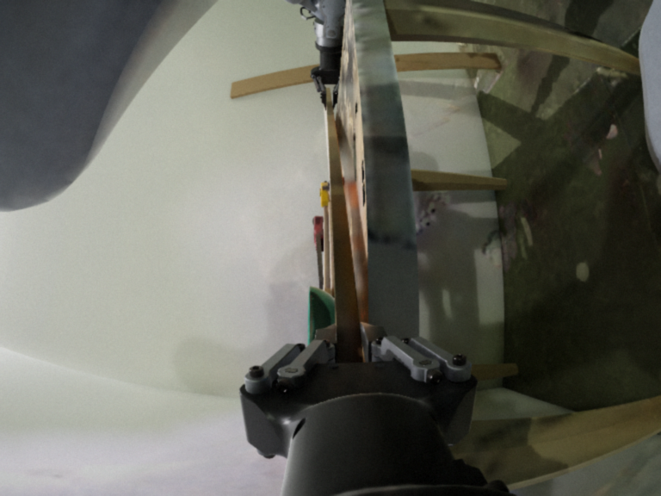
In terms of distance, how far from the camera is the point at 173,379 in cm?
96.2

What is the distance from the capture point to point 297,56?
1239 millimetres

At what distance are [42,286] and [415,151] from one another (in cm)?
166.6

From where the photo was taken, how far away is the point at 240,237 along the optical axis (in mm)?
1070

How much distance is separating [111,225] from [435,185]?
1211 millimetres

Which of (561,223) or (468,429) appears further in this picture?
(561,223)

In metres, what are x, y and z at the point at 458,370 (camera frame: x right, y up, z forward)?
(0.047, -0.045, 0.107)

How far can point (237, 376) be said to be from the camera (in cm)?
97.7

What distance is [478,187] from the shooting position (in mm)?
1041

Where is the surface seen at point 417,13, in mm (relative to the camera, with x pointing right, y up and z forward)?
(120, 322, 350)

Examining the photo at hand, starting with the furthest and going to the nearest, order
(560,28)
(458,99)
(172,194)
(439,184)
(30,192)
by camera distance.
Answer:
(458,99) > (172,194) > (439,184) > (560,28) > (30,192)

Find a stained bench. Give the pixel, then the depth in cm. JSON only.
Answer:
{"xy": [383, 96], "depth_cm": 29.4}

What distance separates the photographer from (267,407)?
0.100 meters

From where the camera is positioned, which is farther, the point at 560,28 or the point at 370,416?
the point at 560,28

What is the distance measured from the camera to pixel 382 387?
0.112 meters

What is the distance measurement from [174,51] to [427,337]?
167.9cm

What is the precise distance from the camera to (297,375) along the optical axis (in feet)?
0.369

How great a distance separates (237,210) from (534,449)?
106.0cm
